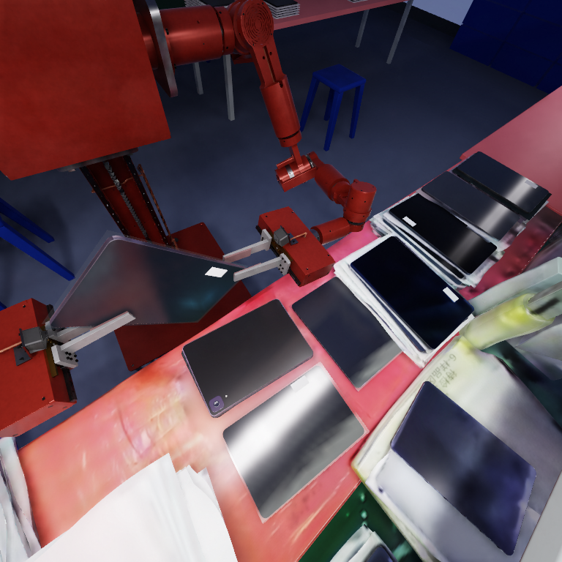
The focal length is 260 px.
Q: Would you say the stack tablet at pixel 459,238 sits under 50 inches away from the camera? (yes/no)
A: Yes.
Q: Depth of the spot at 284,296 from the viewer, in inches? No need to be exact. Don't use digits.
A: Twenty-seven inches.
Q: Is it more than 41 inches from the camera to the spot at 464,459? (yes/no)
A: No.
Q: How do the spot at 237,184 and the dark grey tablet at pixel 148,296 compare, which is closer to the camera?
A: The dark grey tablet at pixel 148,296.
